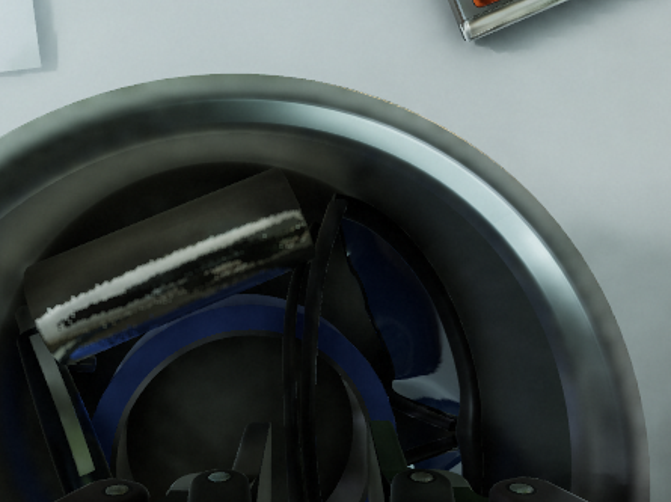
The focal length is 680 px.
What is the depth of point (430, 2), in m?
0.25
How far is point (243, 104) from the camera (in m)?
0.13
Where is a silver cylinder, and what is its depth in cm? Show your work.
Position in the image: (109, 312)
Endpoints: (33, 322), (302, 213)
Apparent size = sqrt((302 - 33)**2 + (322 - 213)**2) = 290 px
Actual size ~ 8.1 cm
Depth = focal length * actual size / apparent size = 680 * 8.1 / 290 = 19.0 cm
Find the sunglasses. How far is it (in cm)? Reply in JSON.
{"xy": [401, 293], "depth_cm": 22.3}
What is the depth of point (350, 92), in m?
0.13
